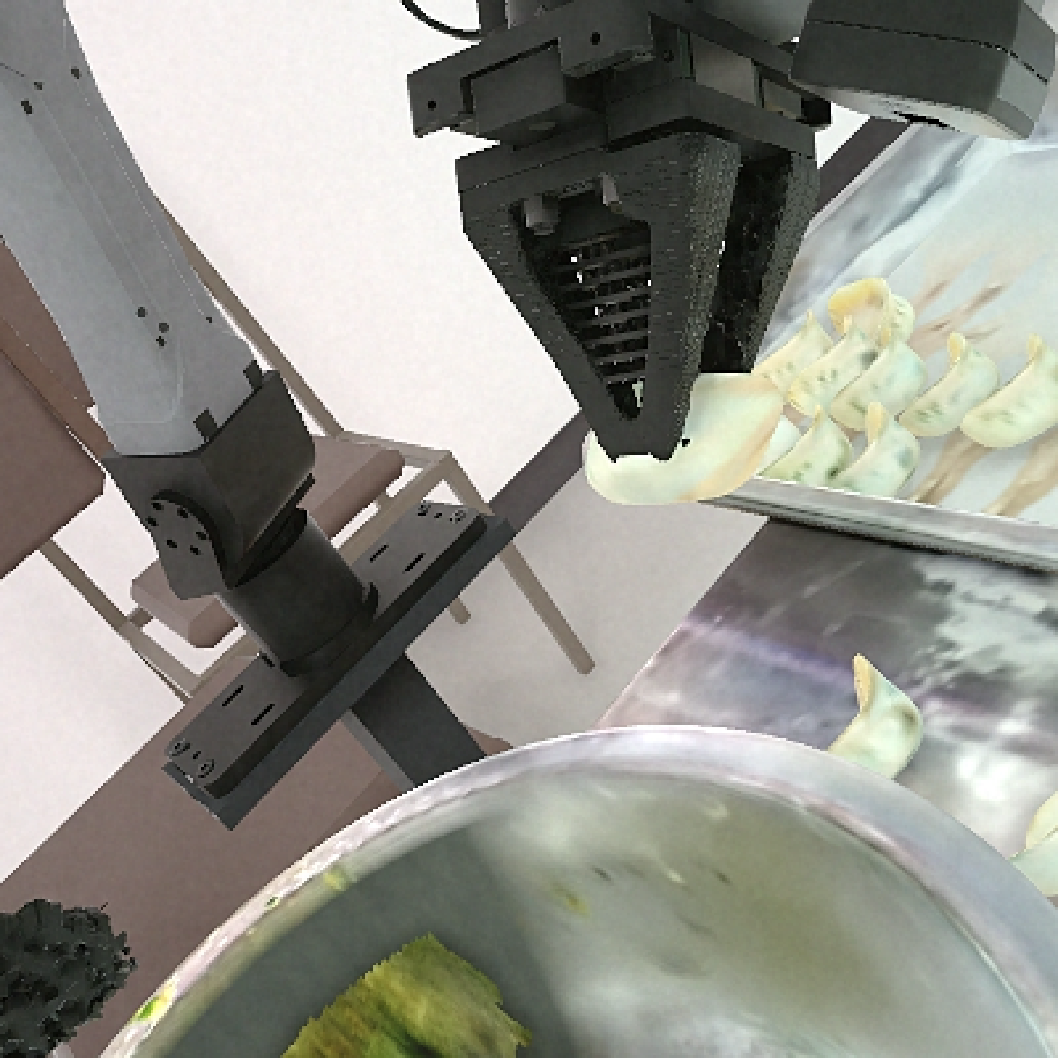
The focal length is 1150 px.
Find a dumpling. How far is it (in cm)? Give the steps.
Location: (707, 469)
Endpoints: (603, 494), (781, 396)
Span in the image = √((781 − 603)² + (494 − 396)²) = 203 px
True span ≈ 5.0 cm
Distance from the camera = focal length × true span / span in the image = 1150 × 5.0 / 203 = 28.3 cm
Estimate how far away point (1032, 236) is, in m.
0.572
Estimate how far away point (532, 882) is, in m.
0.334
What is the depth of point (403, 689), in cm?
60.9
